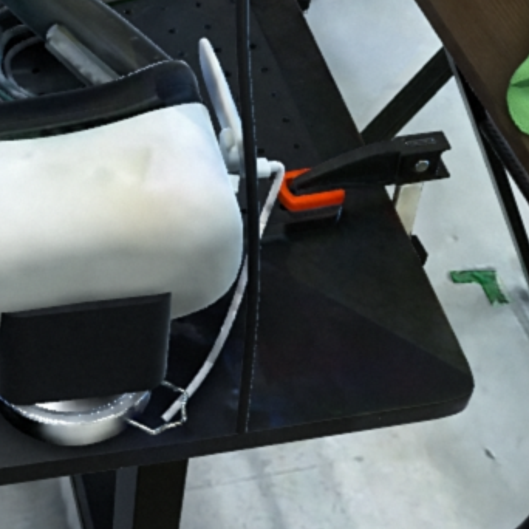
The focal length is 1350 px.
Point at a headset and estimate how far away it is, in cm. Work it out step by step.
Pixel: (116, 245)
Opposite edges: (47, 94), (120, 394)
Apparent span = √((120 - 47)² + (394 - 94)²) = 309 px
Physical span ≈ 15.6 cm
Depth = focal length · physical span / apparent span = 1350 · 15.6 / 309 = 68.2 cm
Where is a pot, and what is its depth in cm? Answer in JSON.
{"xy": [81, 415], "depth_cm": 69.8}
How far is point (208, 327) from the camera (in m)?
0.78
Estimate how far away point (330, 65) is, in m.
2.06
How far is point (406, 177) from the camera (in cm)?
83.2
